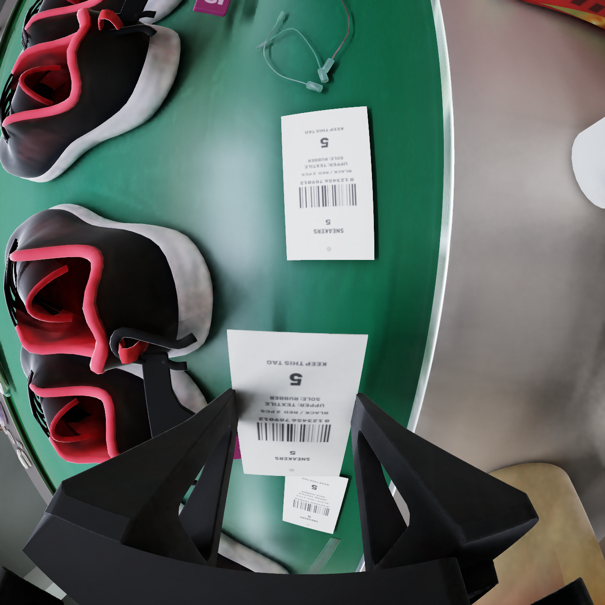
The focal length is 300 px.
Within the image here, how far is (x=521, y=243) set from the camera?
106mm

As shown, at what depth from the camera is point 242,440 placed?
116 millimetres

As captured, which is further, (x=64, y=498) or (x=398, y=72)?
(x=398, y=72)

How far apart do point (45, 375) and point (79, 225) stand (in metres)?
0.12

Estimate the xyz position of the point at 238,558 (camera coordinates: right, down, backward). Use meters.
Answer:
(-0.068, 0.271, -0.230)

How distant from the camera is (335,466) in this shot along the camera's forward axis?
124mm

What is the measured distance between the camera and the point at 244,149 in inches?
6.05

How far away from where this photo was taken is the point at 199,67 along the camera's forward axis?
14.8 centimetres

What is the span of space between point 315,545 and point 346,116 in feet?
1.11

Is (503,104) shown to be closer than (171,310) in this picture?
Yes

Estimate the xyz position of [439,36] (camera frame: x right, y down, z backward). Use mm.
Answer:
(70, -135, -98)

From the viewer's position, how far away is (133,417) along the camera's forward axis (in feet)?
0.52

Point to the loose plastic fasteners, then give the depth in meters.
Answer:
(318, 89), 0.129 meters

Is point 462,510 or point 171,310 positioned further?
point 171,310

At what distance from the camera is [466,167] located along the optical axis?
106mm

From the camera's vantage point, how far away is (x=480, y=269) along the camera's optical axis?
0.12 m

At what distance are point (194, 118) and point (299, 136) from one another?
0.08 metres

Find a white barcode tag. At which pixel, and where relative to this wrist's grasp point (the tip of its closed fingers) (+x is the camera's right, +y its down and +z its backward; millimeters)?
(287,395), offset (-3, -5, 5)

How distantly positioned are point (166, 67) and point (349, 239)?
0.17 metres
